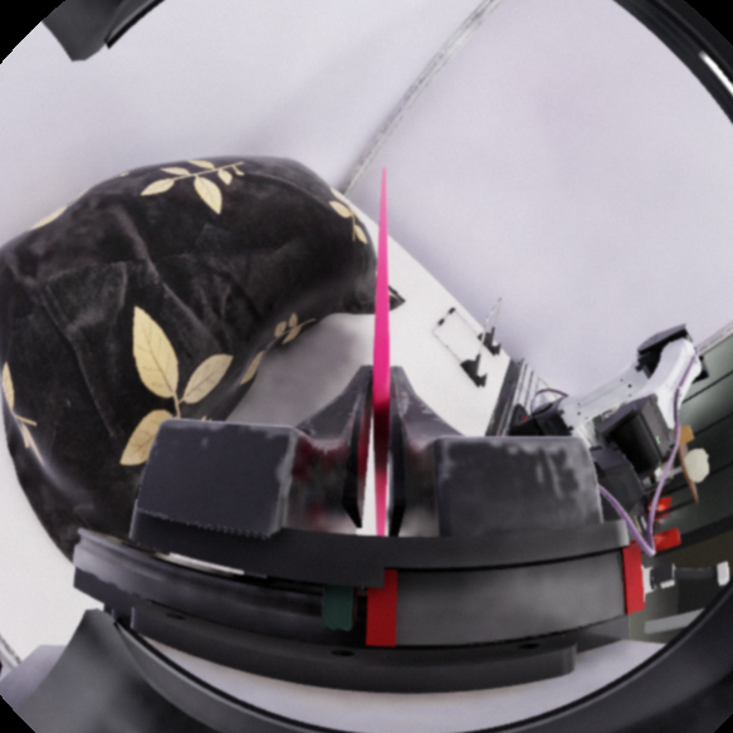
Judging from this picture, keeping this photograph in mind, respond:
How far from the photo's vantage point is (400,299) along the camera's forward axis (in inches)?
29.01

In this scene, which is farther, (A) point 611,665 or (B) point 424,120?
(B) point 424,120

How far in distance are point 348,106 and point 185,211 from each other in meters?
0.534

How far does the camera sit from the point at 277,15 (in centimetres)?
27.1

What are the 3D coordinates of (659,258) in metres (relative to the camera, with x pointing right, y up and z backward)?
(0.726, 0.280, -0.587)

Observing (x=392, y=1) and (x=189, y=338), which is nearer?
(x=189, y=338)

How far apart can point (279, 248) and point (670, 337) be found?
1.913 ft

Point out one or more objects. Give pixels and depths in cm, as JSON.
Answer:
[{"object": "metal stand", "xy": [479, 380], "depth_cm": 71.8}, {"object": "whiteboard", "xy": [381, 287], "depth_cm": 14.2}]

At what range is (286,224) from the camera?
37.9cm

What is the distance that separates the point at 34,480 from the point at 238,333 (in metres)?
0.292

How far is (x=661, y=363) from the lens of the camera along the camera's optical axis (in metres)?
0.364

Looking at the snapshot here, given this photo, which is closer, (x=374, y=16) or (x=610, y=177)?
(x=374, y=16)

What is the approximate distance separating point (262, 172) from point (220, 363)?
260mm

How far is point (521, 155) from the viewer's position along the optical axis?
65.4 centimetres

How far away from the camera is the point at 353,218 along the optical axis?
50.9 cm

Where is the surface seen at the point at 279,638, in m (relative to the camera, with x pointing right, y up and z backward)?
(-0.010, -0.030, -0.029)

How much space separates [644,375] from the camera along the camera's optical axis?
1.449 ft

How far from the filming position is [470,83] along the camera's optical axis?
1.976ft
